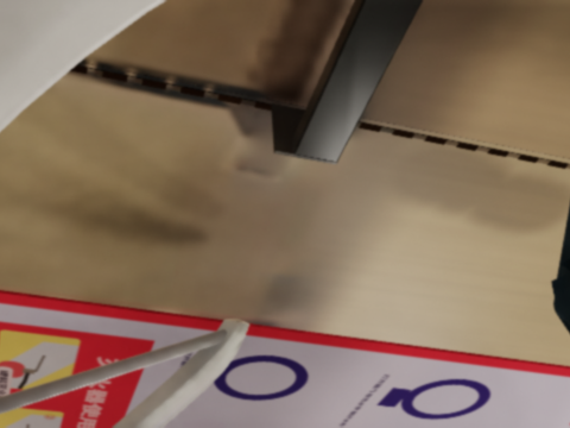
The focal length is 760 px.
1. please estimate depth for the clothes rack at (347, 85)
roughly 434 mm
2. closer one? the hanger at (183, 379) / the spot at pixel (483, 281)
the hanger at (183, 379)
3. How far back from the lens is the spot at pixel (118, 23)?
roughly 123 mm
